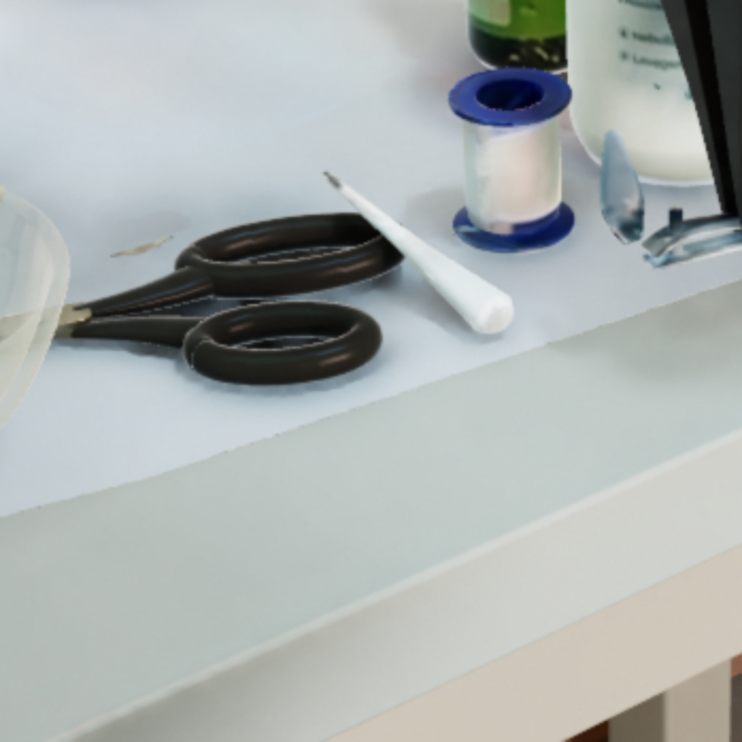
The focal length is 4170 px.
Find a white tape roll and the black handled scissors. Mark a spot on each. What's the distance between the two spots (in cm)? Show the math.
White tape roll: pixel (494, 147), depth: about 101.3 cm
Black handled scissors: pixel (353, 349), depth: about 96.6 cm
Gap in the image plane: about 5.8 cm
Depth gap = 101.3 - 96.6 = 4.7 cm
Total distance = sqrt(gap in the image plane^2 + depth gap^2) = sqrt(5.8^2 + 4.7^2) = 7.5 cm
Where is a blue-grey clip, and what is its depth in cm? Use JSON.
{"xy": [664, 241], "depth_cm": 96.5}
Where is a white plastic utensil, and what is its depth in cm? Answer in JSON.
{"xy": [483, 309], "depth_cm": 98.0}
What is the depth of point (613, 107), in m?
1.046
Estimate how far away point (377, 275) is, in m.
1.007
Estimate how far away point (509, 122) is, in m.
1.005
